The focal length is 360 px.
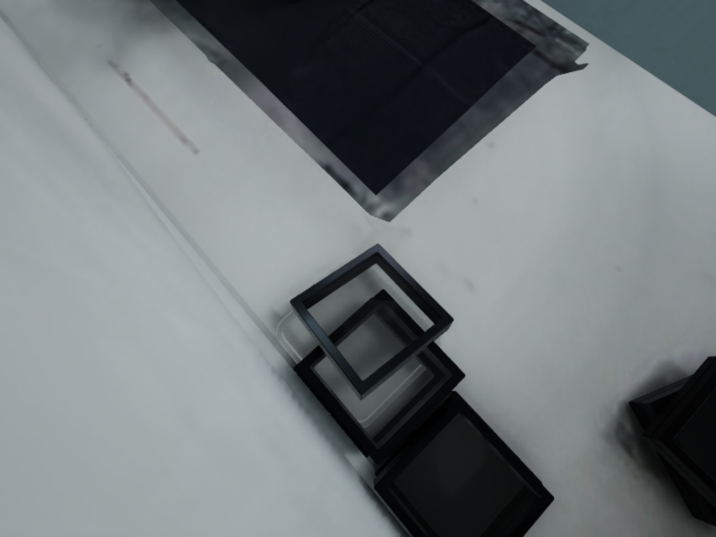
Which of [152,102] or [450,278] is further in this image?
[152,102]

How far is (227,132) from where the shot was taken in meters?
0.40

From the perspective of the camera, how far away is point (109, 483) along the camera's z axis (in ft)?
0.24

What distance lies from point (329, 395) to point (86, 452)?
0.672ft

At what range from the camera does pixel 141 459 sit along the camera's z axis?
8.6 centimetres

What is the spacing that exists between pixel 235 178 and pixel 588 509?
17.11 inches

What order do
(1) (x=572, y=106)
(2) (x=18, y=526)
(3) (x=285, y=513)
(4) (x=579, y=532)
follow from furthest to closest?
(1) (x=572, y=106)
(4) (x=579, y=532)
(3) (x=285, y=513)
(2) (x=18, y=526)

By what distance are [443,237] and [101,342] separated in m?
0.30

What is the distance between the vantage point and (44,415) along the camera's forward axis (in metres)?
0.07

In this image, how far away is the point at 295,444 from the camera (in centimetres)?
20.3

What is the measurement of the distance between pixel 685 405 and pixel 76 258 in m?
0.39

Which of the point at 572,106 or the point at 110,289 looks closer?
the point at 110,289

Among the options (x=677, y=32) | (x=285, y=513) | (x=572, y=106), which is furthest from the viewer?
(x=677, y=32)

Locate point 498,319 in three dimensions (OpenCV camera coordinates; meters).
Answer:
(0.129, 0.047, 0.332)

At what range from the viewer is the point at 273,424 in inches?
7.73

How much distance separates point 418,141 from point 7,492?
39.5 cm

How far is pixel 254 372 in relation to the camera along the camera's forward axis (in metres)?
0.25

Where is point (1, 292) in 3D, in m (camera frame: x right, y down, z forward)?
(-0.086, 0.006, 0.086)

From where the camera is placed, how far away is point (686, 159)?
0.38 m

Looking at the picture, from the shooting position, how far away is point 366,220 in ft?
1.19

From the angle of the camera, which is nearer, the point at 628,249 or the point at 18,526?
the point at 18,526

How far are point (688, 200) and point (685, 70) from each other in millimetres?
1478

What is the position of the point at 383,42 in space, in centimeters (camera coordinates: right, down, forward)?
(3.0, -26.9, 42.7)
